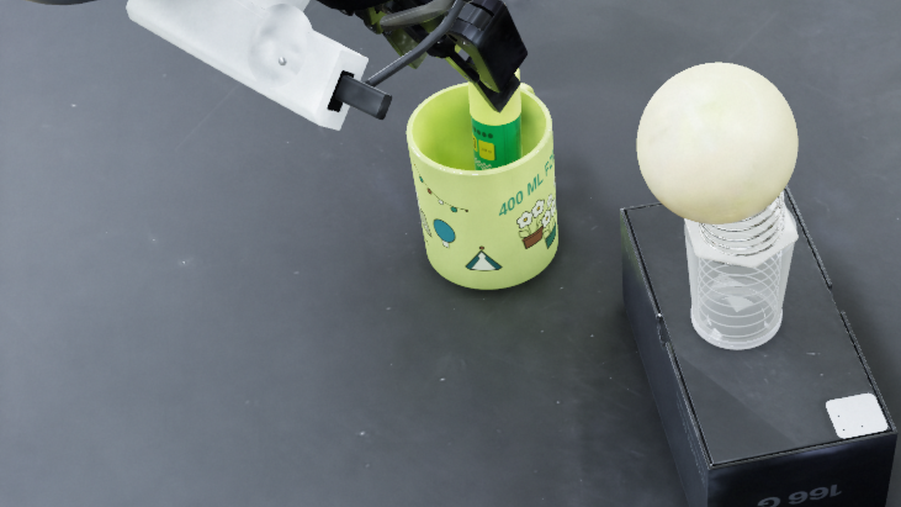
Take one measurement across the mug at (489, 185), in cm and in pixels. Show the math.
Physical size ≈ 8.3 cm
Opposite edges: (415, 189), (554, 182)
Apparent size = √((554 − 415)² + (189 − 182)²) = 139 px
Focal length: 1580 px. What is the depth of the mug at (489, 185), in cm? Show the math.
Distance = focal length × physical size ÷ apparent size = 1580 × 8.3 ÷ 139 = 94.3 cm
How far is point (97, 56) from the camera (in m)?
1.138
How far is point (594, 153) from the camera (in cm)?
105.9
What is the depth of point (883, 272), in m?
0.982
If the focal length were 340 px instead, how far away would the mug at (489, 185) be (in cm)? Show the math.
Distance = focal length × physical size ÷ apparent size = 340 × 8.3 ÷ 139 = 20.3 cm
